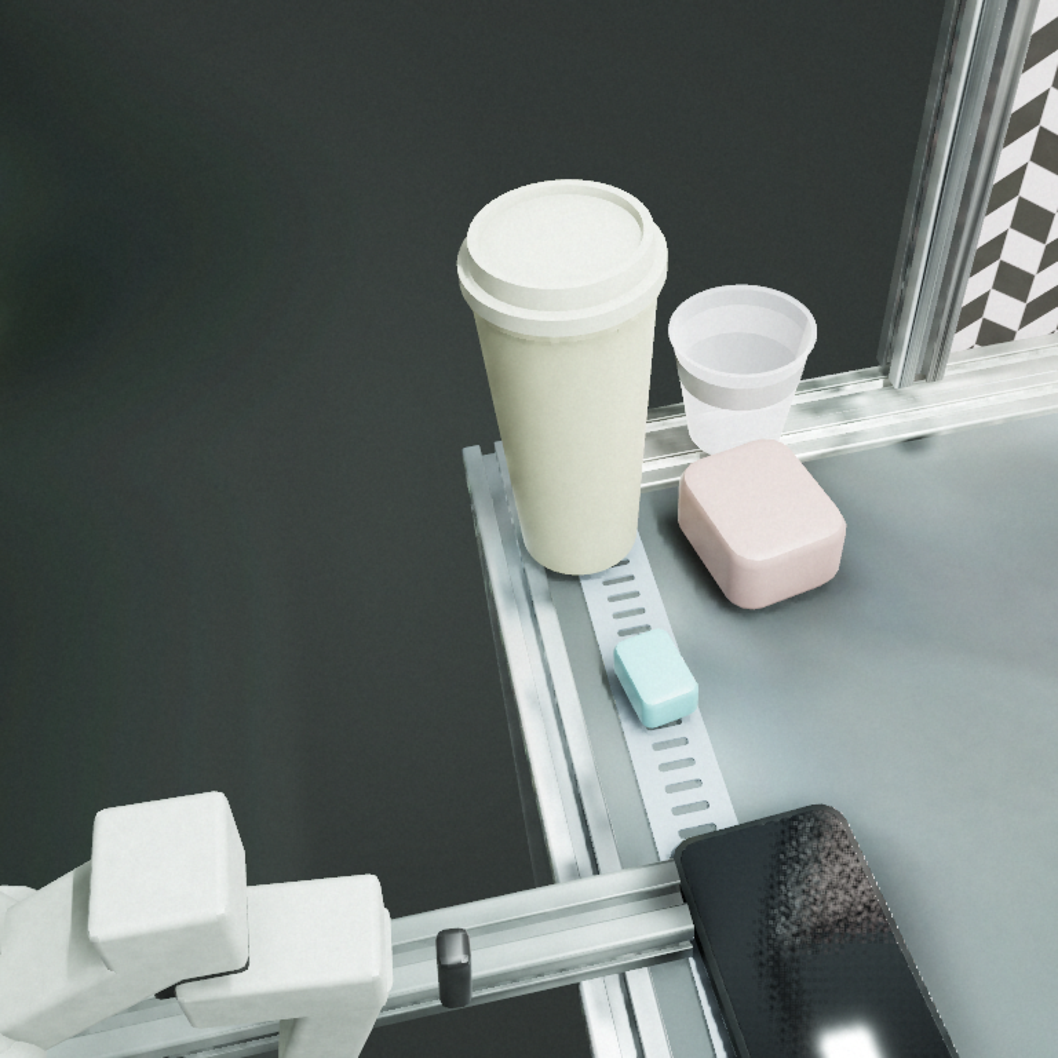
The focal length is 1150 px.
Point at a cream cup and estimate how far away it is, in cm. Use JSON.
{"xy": [548, 356], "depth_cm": 46.5}
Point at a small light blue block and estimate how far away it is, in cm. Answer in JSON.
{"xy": [660, 699], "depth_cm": 51.1}
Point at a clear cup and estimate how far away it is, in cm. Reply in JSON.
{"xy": [732, 379], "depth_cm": 57.7}
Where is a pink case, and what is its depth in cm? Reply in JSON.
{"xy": [736, 504], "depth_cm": 55.6}
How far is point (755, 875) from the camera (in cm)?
46.6
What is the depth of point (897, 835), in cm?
49.0
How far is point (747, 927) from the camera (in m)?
0.45
